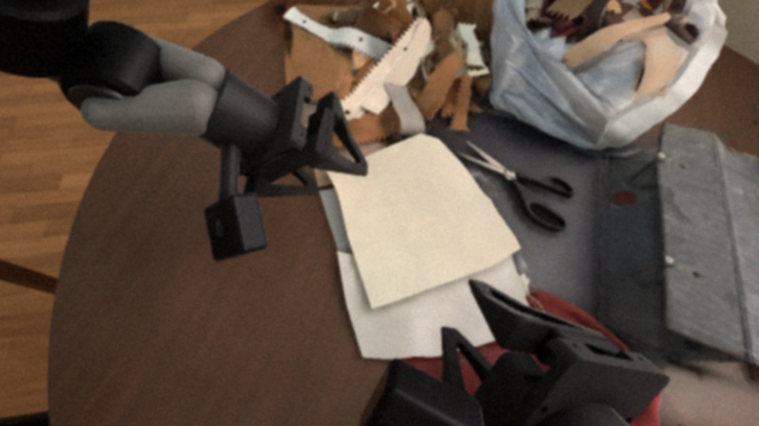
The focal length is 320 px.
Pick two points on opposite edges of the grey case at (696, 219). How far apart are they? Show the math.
Actual size ≈ 26.1 cm
Endpoints: (691, 361), (700, 130)
Size in pixels = √((700 - 691)² + (361 - 130)²) = 231 px
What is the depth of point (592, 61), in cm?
37.0
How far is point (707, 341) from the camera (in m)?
0.273
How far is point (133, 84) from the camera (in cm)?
20.8
